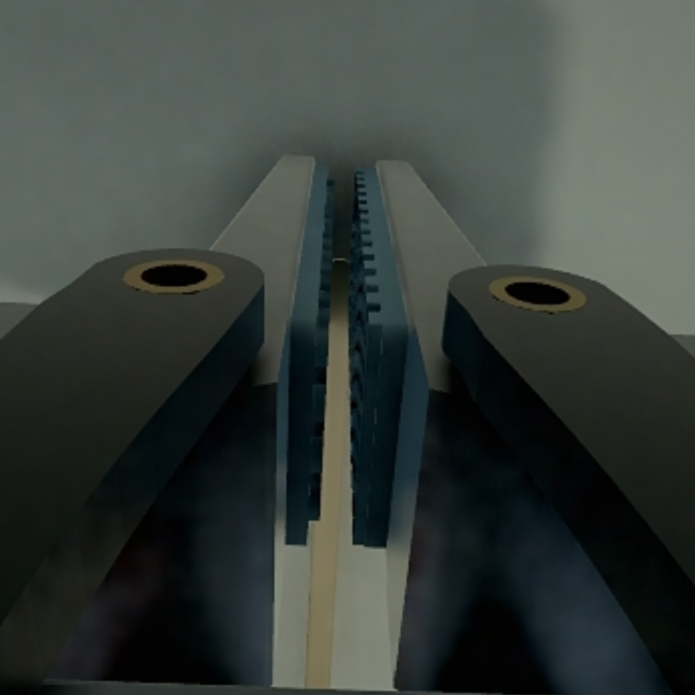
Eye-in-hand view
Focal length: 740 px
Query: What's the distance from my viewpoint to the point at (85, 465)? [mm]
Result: 27
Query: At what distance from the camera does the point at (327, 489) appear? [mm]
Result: 127
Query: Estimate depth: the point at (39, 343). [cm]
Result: 3.6
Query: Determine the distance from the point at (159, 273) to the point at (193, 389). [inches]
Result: 0.6
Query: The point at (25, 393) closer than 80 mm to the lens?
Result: yes
